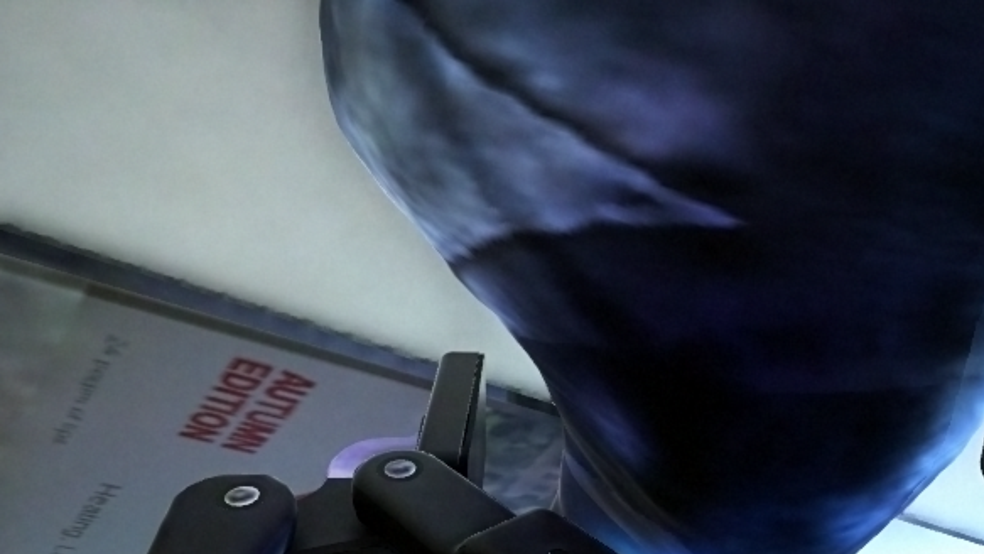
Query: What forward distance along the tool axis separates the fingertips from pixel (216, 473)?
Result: 1.8cm.
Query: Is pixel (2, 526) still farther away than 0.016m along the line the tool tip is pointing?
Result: Yep.
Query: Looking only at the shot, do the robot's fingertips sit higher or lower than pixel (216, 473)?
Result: Higher.
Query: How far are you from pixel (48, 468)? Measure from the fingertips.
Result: 14.6cm.
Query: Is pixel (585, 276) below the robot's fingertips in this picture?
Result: Nope.
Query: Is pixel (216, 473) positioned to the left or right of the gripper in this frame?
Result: Left.
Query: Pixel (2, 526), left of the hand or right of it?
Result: Left.
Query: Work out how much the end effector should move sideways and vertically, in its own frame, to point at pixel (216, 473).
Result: Left: 10.7cm, down: 3.5cm.
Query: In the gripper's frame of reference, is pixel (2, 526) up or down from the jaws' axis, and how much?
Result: Down: 5.7cm.
